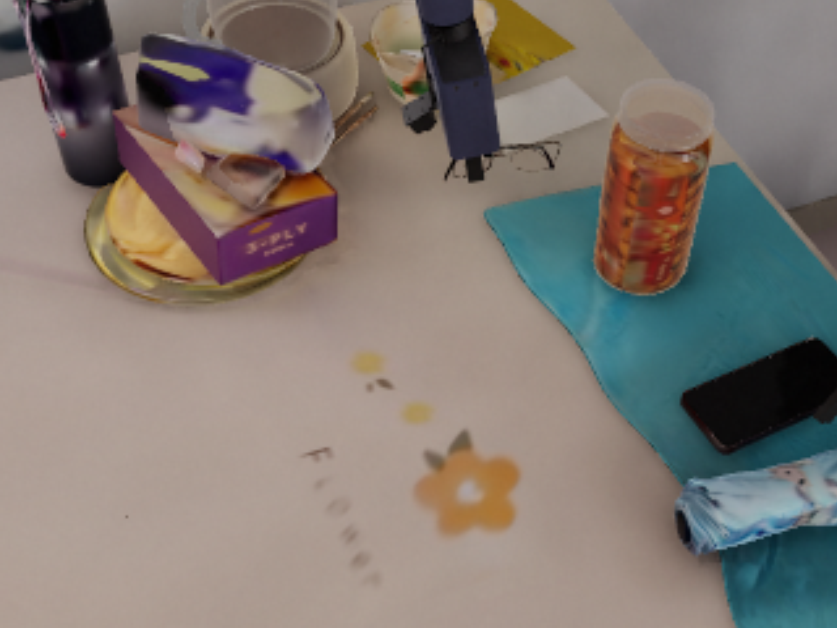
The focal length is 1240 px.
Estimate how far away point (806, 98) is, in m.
2.148
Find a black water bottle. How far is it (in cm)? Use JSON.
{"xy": [61, 30], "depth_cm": 118.5}
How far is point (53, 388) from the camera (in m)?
1.171
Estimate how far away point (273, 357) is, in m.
1.210
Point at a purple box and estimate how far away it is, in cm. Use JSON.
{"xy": [283, 221], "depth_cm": 120.9}
